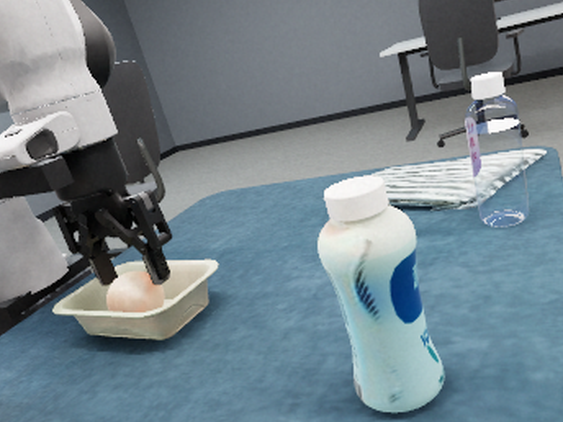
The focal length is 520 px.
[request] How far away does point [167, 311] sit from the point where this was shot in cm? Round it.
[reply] 56
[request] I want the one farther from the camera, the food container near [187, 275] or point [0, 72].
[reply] food container near [187, 275]
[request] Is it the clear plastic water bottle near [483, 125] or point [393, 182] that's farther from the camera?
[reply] point [393, 182]
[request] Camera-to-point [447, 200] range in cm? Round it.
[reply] 70
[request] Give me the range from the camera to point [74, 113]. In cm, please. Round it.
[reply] 52
